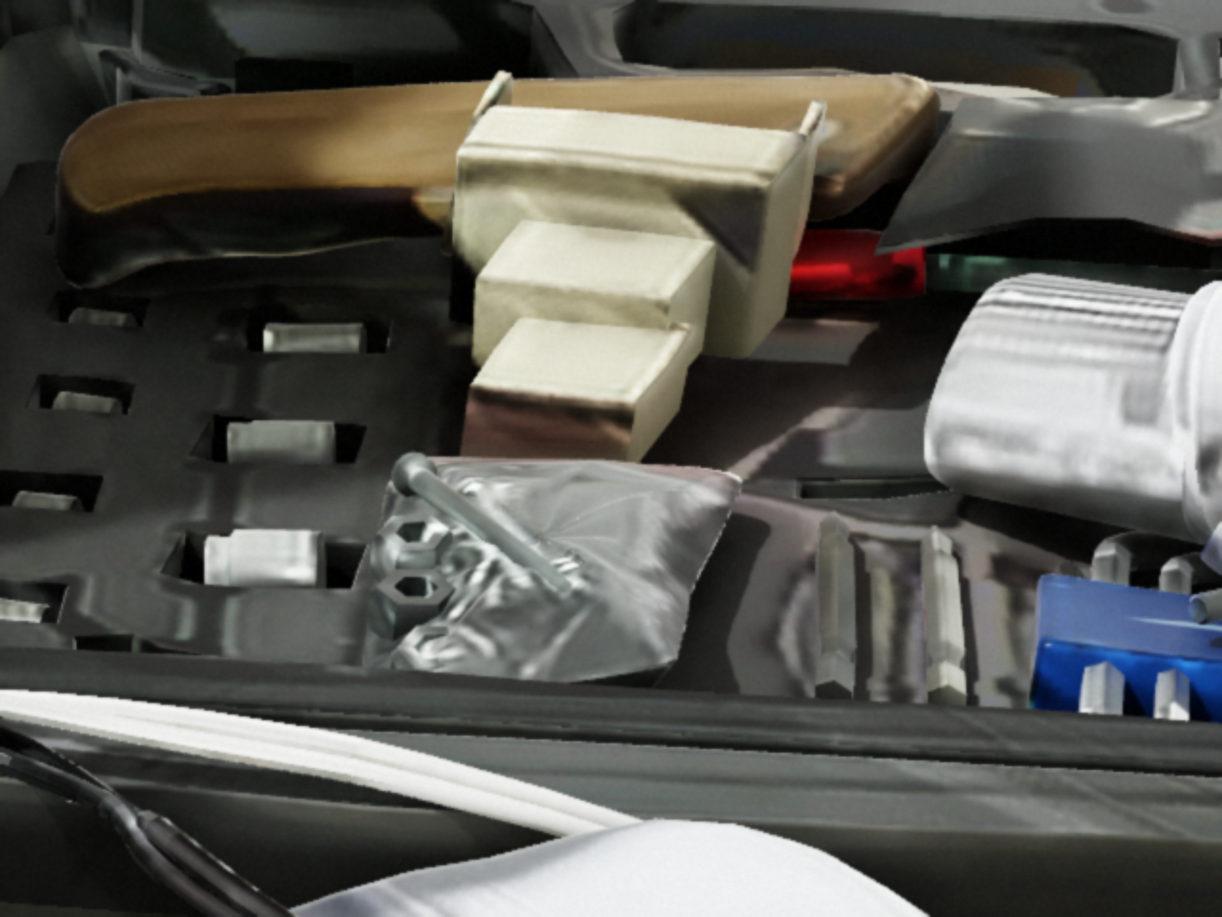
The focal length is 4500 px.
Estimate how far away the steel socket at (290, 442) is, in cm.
66.7
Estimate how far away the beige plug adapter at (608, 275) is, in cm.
67.7
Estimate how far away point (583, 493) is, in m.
0.615
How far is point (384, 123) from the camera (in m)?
0.699
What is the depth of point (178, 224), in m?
0.690
